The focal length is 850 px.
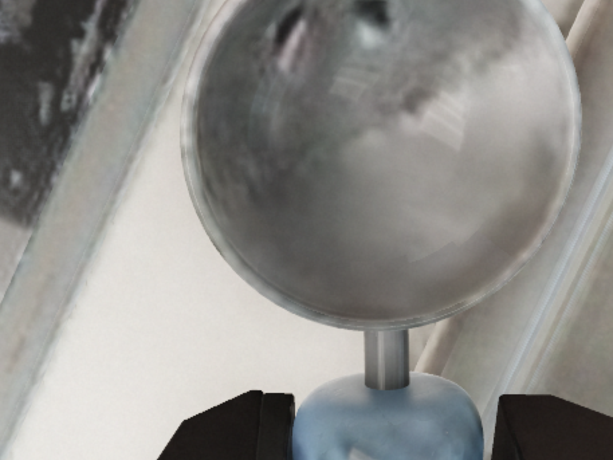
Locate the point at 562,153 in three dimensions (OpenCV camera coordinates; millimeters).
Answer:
(24, -7, 79)

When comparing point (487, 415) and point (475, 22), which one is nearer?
point (475, 22)

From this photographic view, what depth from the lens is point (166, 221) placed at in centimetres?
12.6

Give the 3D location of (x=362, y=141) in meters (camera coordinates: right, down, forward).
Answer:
(0.006, -0.009, 0.091)

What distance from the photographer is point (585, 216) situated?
0.386ft

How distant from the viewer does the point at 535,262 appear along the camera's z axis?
11.8cm

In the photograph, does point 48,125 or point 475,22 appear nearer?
point 475,22

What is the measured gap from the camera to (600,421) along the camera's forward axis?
8.2cm

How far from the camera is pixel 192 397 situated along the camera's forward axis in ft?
0.418

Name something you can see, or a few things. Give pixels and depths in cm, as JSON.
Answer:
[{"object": "blue handled utensil", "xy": [329, 154], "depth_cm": 9.0}]

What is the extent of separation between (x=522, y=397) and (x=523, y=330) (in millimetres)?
32

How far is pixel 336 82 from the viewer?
0.089 m

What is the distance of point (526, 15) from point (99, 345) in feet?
0.264

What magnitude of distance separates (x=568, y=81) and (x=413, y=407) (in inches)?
1.29

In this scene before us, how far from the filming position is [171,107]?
4.92 inches

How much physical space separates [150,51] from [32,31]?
0.66 inches

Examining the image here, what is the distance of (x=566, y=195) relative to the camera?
0.078 m

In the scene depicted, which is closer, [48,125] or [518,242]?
[518,242]
